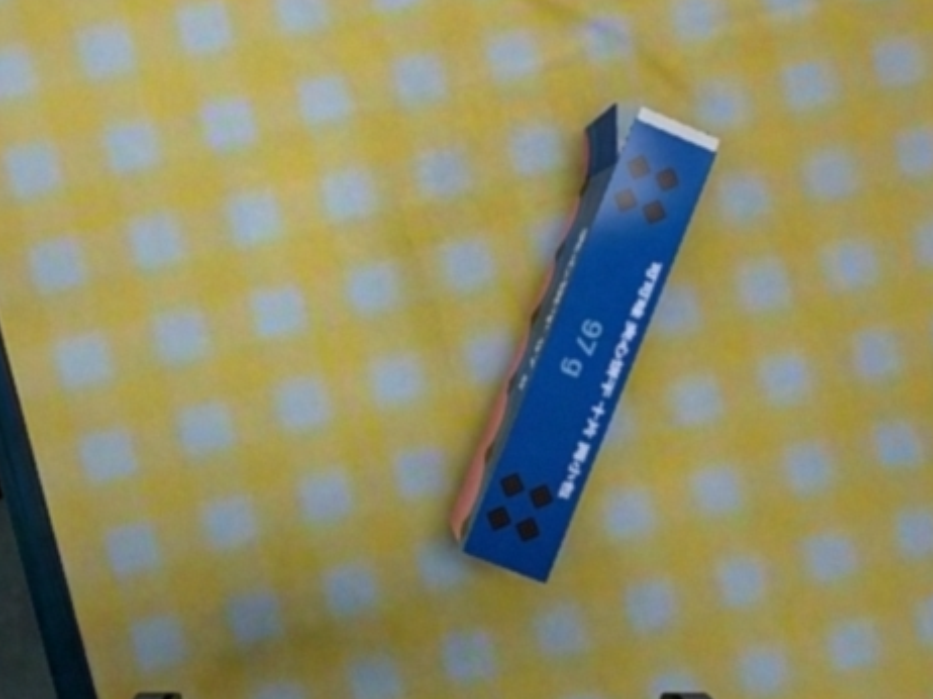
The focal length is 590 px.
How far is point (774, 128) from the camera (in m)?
0.353
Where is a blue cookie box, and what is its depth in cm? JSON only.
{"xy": [645, 196], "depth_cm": 30.2}
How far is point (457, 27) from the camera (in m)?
0.344
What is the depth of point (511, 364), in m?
0.345
